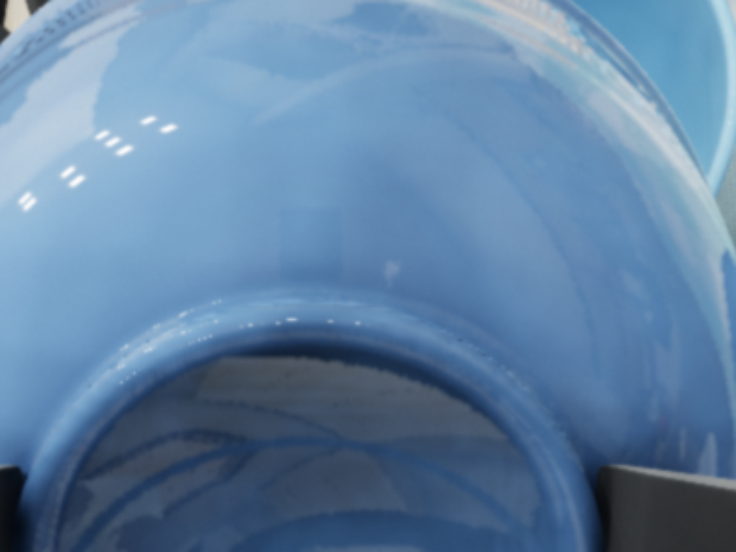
Operator: Checking: how far is the spot at (x=525, y=162) from my camera right now?
(A) 11.0 cm (B) 5.6 cm
Robot: (A)
Operator: What is the distance between the spot at (x=279, y=89) and the spot at (x=495, y=193), measured point to point?
(A) 1.4 cm (B) 2.8 cm
Robot: (B)
Operator: How far back from the lens is the spot at (x=510, y=297)?
(A) 45.3 cm (B) 10.6 cm (C) 27.9 cm (D) 17.2 cm
Robot: (B)
